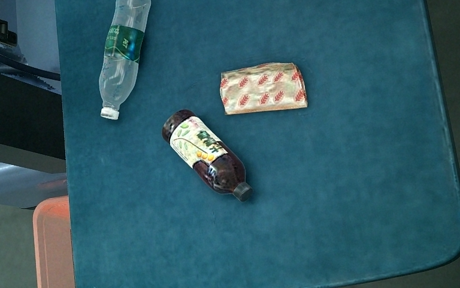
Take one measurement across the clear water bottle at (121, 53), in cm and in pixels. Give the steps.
Real size: about 6.2 cm
Edge pixels: (104, 50), (139, 56)
Apparent size = sqrt((139 - 104)^2 + (56 - 50)^2) = 36 px
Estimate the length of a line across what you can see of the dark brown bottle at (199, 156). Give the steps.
Real size: about 6.5 cm
Edge pixels: (190, 166), (218, 138)
Apparent size = sqrt((218 - 190)^2 + (166 - 138)^2) = 40 px
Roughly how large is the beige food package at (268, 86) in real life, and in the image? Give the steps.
Real size: about 14.8 cm
Edge pixels: (219, 91), (304, 83)
Apparent size = sqrt((304 - 219)^2 + (91 - 83)^2) = 85 px
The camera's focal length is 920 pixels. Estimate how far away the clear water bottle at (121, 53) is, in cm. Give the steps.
Distance = focal length * real size / apparent size = 920 * 6.2 / 36 = 158.4 cm
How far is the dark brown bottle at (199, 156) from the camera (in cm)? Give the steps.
Distance = focal length * real size / apparent size = 920 * 6.5 / 40 = 149.5 cm
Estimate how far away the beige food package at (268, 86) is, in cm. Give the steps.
Distance = focal length * real size / apparent size = 920 * 14.8 / 85 = 160.2 cm
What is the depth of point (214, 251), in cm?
153.1
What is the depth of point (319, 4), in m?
1.519
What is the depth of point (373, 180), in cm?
142.4
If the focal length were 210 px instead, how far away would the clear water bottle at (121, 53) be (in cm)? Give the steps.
Distance = focal length * real size / apparent size = 210 * 6.2 / 36 = 36.2 cm
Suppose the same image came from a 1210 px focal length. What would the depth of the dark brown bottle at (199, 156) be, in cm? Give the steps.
Distance = focal length * real size / apparent size = 1210 * 6.5 / 40 = 196.6 cm
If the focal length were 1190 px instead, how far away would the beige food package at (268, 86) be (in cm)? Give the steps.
Distance = focal length * real size / apparent size = 1190 * 14.8 / 85 = 207.2 cm
